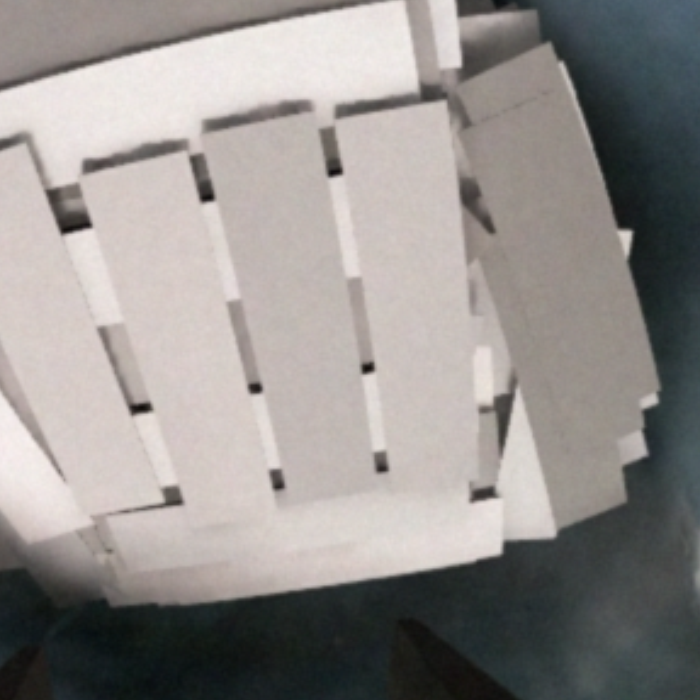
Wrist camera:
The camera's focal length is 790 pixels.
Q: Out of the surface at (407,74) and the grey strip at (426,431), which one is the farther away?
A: The grey strip at (426,431) is the more distant one.
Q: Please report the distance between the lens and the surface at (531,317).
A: That's 29.1 cm.
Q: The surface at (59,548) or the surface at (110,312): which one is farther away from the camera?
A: The surface at (59,548) is more distant.
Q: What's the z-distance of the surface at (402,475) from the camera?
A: Roughly 30.9 cm from the viewpoint.
